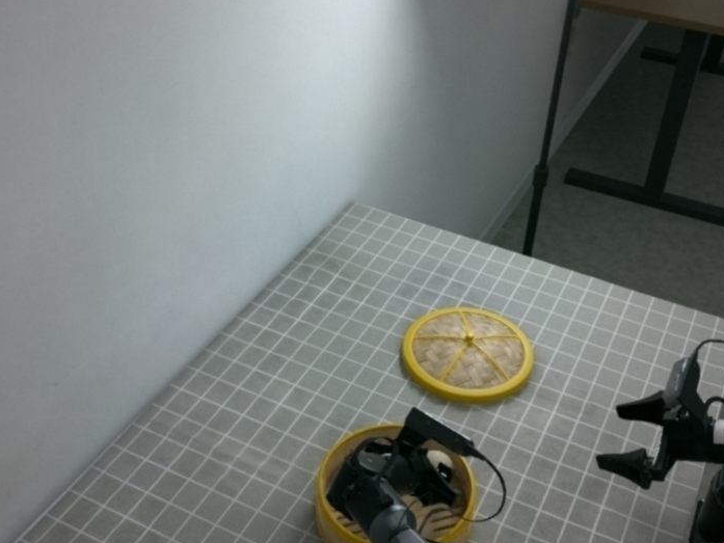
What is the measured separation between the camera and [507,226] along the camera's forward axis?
3.116 metres

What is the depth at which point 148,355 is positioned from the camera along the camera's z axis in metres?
1.347

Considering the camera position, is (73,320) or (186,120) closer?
(73,320)

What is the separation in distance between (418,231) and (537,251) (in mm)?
1316

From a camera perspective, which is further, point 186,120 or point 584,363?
point 584,363

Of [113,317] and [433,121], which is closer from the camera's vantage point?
[113,317]

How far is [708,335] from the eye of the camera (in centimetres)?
155.1

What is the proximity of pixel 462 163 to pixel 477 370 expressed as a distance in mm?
1177

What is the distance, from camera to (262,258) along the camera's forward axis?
1.583 meters

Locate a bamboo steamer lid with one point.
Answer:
[437, 340]

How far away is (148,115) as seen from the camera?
3.830 ft

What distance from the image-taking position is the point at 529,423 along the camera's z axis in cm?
137.6

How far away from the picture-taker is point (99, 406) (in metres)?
1.273

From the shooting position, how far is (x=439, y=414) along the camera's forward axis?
4.548ft

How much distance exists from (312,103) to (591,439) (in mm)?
746

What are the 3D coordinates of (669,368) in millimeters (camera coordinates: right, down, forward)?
(521, 164, 1484)

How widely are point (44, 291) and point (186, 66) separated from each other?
0.360 metres

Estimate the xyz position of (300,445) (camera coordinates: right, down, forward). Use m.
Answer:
(-0.093, 0.264, 1.329)
